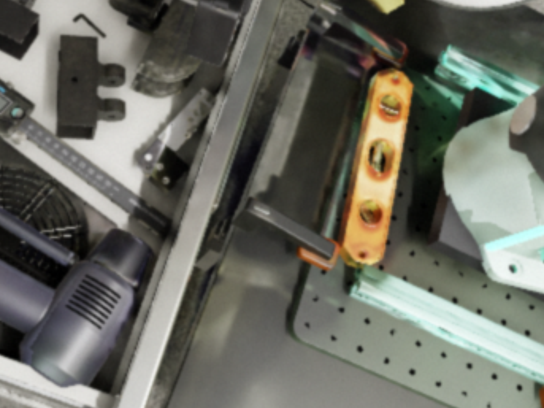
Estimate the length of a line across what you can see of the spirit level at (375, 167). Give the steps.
True span ≈ 4.3 cm
Edges: (354, 164), (397, 172)
Span in pixels = √((397 − 354)² + (172 − 164)²) = 44 px
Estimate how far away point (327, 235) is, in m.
0.669
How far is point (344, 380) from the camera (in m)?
0.633
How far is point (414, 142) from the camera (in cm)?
73.5
